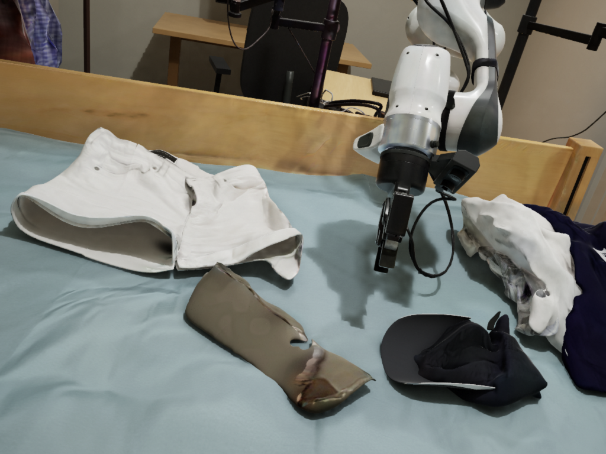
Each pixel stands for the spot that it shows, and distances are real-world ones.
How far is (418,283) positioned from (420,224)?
22.5 cm

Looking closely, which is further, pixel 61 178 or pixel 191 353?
pixel 61 178

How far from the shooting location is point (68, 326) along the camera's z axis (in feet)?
2.422

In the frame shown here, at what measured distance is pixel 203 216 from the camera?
3.431ft

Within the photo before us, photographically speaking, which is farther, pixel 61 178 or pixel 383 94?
pixel 383 94

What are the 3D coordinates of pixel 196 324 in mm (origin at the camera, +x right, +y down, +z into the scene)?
(-151, 138, 798)

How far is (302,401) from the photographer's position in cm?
69.3

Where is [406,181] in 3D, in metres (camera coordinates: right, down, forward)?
(0.149, -0.066, 0.810)

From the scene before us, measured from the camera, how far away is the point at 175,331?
788 millimetres

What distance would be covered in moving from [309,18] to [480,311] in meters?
1.934

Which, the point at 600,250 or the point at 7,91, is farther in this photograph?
the point at 7,91

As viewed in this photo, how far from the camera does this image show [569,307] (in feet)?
2.930

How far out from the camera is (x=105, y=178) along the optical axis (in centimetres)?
107.2

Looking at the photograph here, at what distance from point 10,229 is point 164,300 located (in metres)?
0.302

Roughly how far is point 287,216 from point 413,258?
11.23 inches

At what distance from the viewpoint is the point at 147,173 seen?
108.7 centimetres

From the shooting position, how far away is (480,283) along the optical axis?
1.043 m
